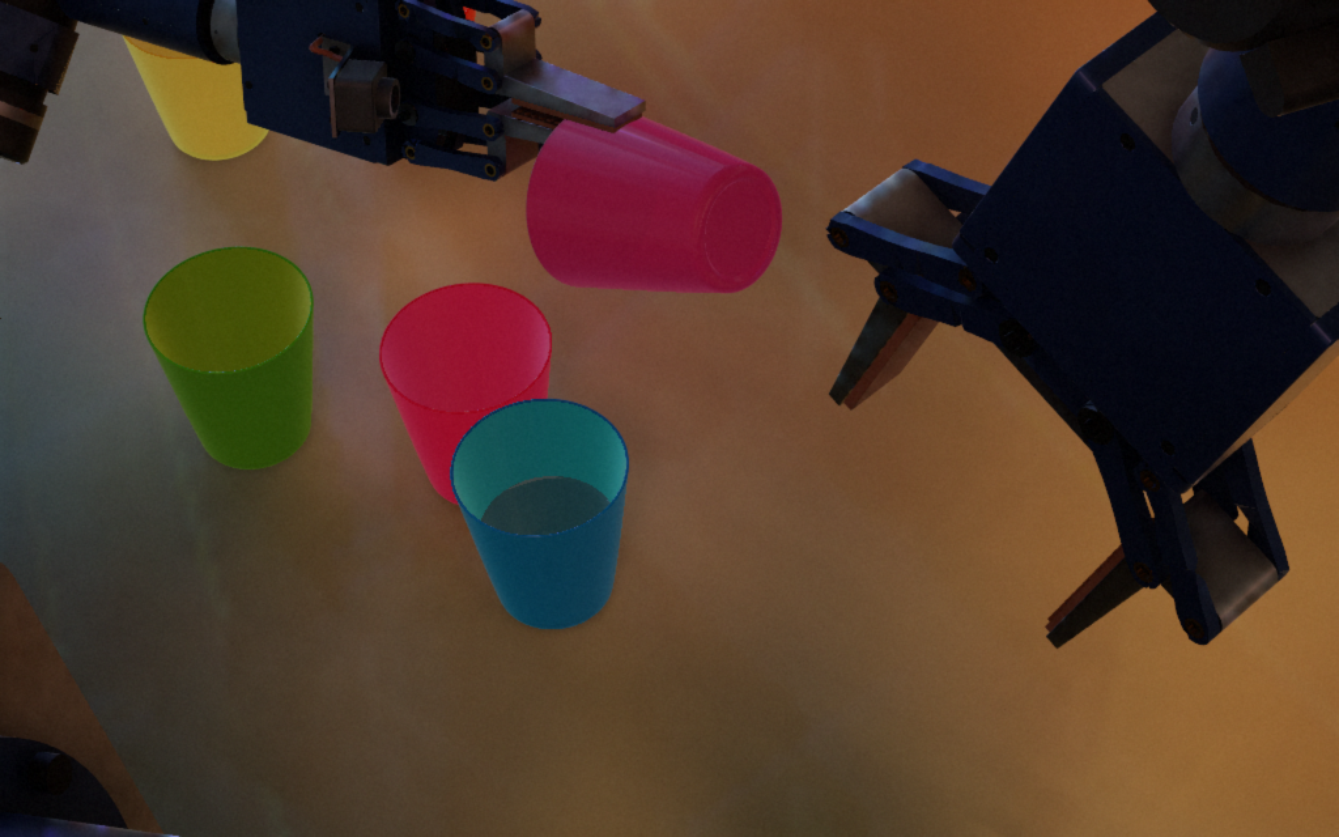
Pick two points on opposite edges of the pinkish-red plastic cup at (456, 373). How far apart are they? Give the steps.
Physical span: about 8.1 cm
Endpoints: (408, 432), (522, 295)
Span in pixels = sqrt((522 - 408)^2 + (432 - 295)^2) = 178 px
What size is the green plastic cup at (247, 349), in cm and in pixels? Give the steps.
Physical span: about 10.2 cm
Endpoints: (199, 253), (297, 449)
Span in pixels = sqrt((297 - 199)^2 + (449 - 253)^2) = 219 px
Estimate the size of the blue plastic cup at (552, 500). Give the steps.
Physical span: about 10.0 cm
Endpoints: (512, 404), (598, 610)
Span in pixels = sqrt((598 - 512)^2 + (610 - 404)^2) = 223 px
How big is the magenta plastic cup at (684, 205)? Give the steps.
Physical span: about 10.5 cm
Endpoints: (527, 197), (781, 211)
Span in pixels = sqrt((781 - 527)^2 + (211 - 197)^2) = 254 px
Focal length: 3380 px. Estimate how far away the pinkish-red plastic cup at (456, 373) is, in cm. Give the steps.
Distance from the camera = focal length * physical span / span in pixels = 3380 * 8.1 / 178 = 153.8 cm
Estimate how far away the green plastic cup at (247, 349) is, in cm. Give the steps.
Distance from the camera = focal length * physical span / span in pixels = 3380 * 10.2 / 219 = 157.4 cm
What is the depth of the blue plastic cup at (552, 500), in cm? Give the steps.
Distance from the camera = focal length * physical span / span in pixels = 3380 * 10.0 / 223 = 151.6 cm
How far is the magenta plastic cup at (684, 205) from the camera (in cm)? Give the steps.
Distance from the camera = focal length * physical span / span in pixels = 3380 * 10.5 / 254 = 139.7 cm
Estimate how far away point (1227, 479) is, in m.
0.829
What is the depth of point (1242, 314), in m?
0.740
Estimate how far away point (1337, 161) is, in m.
0.694
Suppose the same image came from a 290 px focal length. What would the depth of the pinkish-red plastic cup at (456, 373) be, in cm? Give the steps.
Distance from the camera = focal length * physical span / span in pixels = 290 * 8.1 / 178 = 13.2 cm
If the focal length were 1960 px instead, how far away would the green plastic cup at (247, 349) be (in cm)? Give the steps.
Distance from the camera = focal length * physical span / span in pixels = 1960 * 10.2 / 219 = 91.3 cm
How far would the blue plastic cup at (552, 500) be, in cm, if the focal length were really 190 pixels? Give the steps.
Distance from the camera = focal length * physical span / span in pixels = 190 * 10.0 / 223 = 8.5 cm
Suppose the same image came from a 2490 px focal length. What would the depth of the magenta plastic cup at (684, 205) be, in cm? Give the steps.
Distance from the camera = focal length * physical span / span in pixels = 2490 * 10.5 / 254 = 102.9 cm
